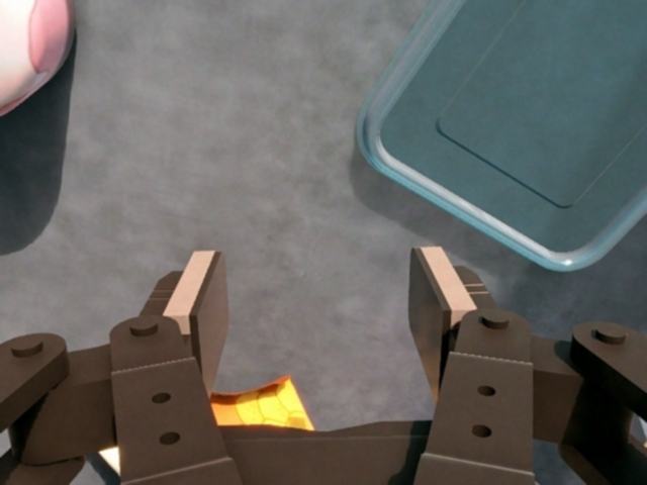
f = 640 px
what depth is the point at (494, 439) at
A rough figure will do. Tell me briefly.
About 0.08 m.
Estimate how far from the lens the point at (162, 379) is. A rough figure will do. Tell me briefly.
About 0.09 m.
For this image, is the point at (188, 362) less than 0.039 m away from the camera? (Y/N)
N
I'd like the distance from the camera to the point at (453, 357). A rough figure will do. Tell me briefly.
That's 0.09 m.
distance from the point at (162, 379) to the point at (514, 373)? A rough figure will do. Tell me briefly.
Somewhere around 0.05 m.
